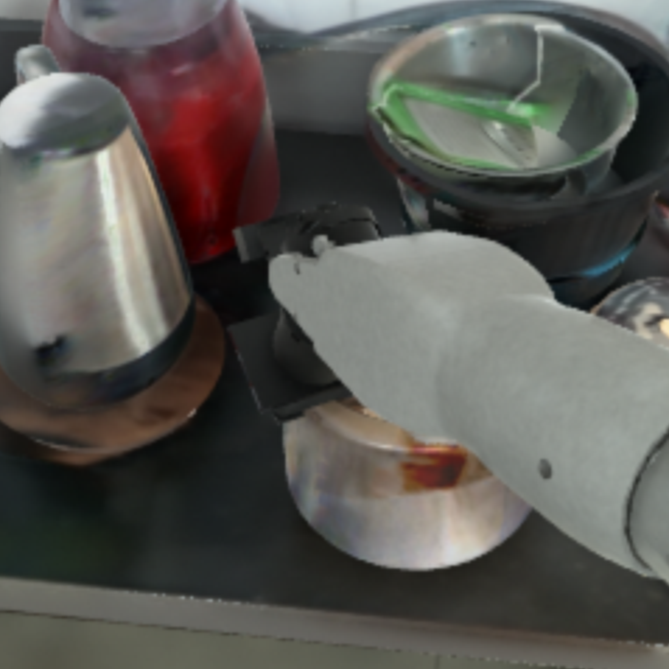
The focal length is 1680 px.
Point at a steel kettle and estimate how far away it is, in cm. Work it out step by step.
Position in the image: (51, 216)
Edge pixels: (62, 73), (104, 408)
Apparent size = √((104 − 62)² + (408 − 73)²) = 338 px
Actual size ≈ 27.3 cm
Distance from the camera = focal length × actual size / apparent size = 1680 × 27.3 / 338 = 135.7 cm
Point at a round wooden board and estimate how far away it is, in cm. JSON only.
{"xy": [96, 429], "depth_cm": 135.9}
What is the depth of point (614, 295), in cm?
145.8
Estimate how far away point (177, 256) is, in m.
1.362
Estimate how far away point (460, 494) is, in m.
1.193
